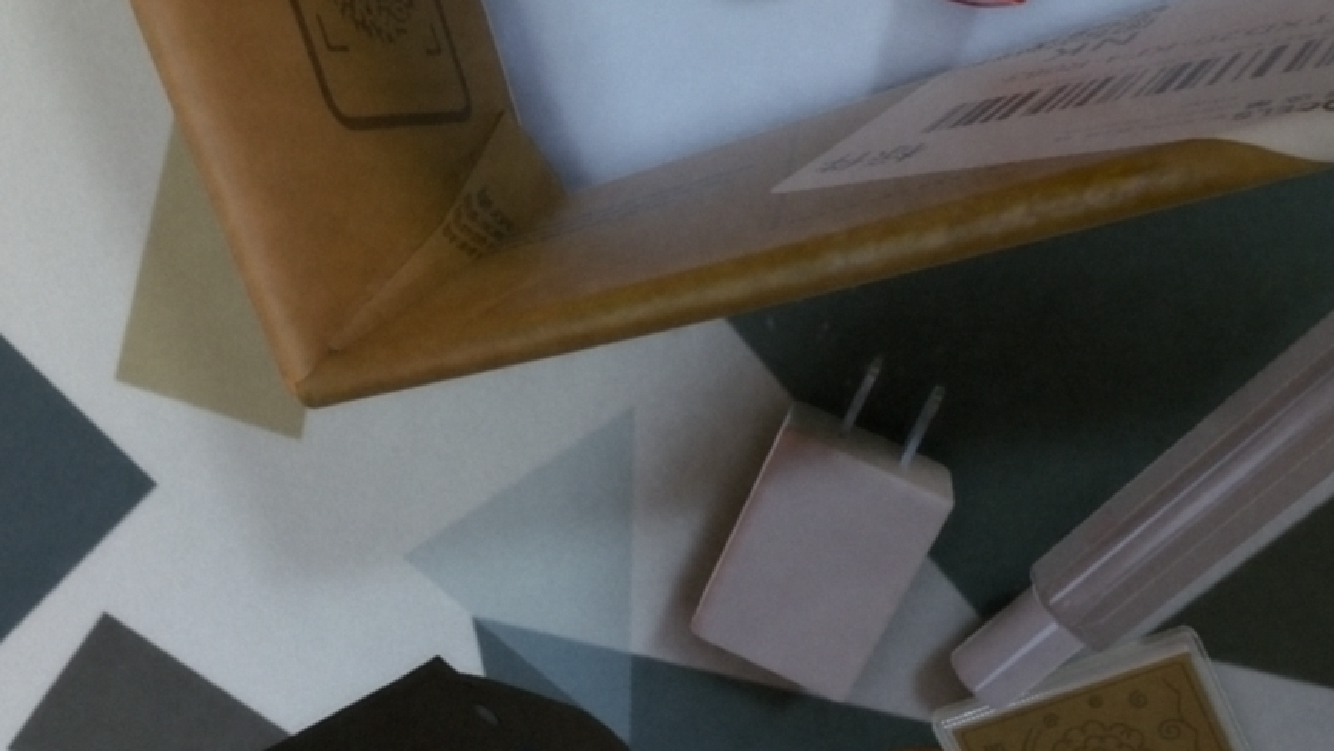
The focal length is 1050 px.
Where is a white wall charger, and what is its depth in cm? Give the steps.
Pixel: (830, 481)
Endpoints: (755, 481), (923, 560)
Size in pixels = sqrt((923 - 755)^2 + (560 - 481)^2) = 186 px
Actual size: about 3.5 cm
Distance = focal length * actual size / size in pixels = 1050 * 3.5 / 186 = 19.8 cm
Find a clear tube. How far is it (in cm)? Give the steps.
Pixel: (1323, 401)
Endpoints: (1220, 405), (1299, 499)
Size in pixels = sqrt((1299 - 1220)^2 + (499 - 405)^2) = 123 px
Actual size: about 2.1 cm
Distance = focal length * actual size / size in pixels = 1050 * 2.1 / 123 = 17.9 cm
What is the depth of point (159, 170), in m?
0.23
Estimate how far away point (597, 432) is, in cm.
22.8
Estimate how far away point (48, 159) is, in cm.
23.7
